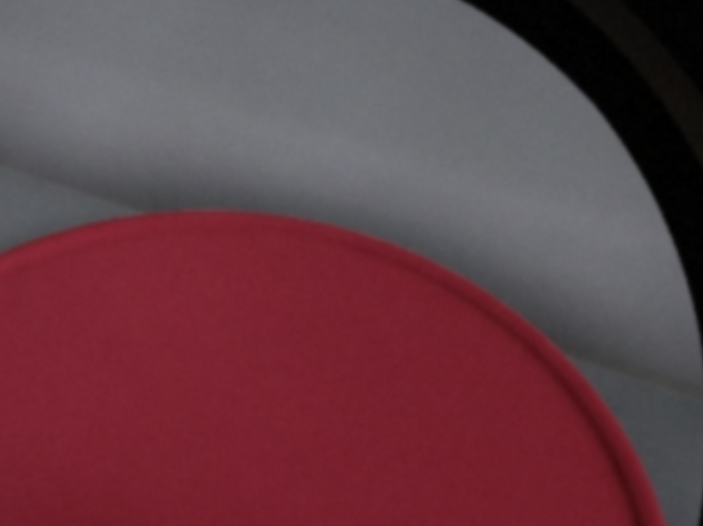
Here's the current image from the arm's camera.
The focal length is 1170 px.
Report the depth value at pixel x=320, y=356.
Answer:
132 mm
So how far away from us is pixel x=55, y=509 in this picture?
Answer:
114 mm
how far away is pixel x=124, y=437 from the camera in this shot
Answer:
121 mm
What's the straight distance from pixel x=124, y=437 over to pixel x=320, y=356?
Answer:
24 mm
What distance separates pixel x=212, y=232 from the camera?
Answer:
145 mm
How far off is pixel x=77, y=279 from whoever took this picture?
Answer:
137 mm
